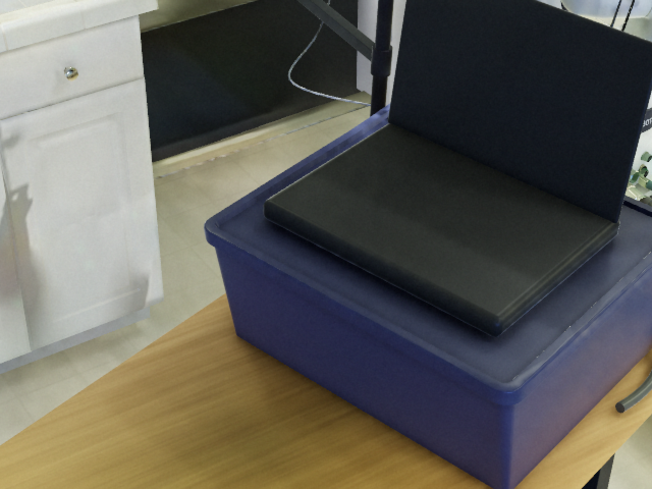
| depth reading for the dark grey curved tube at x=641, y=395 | 183 cm |
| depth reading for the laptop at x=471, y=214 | 179 cm |
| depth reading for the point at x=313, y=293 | 171 cm |
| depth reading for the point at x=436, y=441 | 173 cm |
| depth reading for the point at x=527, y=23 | 177 cm |
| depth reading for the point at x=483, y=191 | 184 cm |
